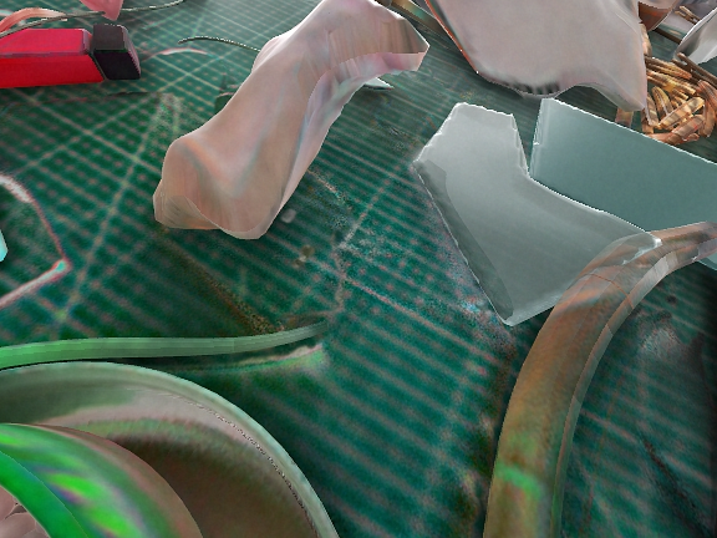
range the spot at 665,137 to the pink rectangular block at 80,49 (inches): 10.5
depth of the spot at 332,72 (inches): 2.5
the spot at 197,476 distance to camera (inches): 2.4
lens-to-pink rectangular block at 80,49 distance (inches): 4.1
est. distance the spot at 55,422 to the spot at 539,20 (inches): 9.3
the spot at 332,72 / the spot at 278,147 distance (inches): 0.8
